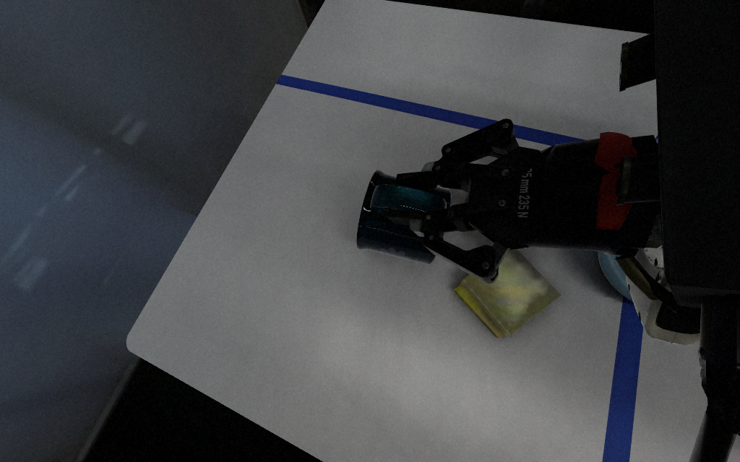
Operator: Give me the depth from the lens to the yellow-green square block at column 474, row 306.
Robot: About 0.301 metres
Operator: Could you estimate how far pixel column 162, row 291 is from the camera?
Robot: About 0.367 metres
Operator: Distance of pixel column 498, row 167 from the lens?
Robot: About 0.188 metres
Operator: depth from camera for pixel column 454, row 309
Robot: About 0.315 metres
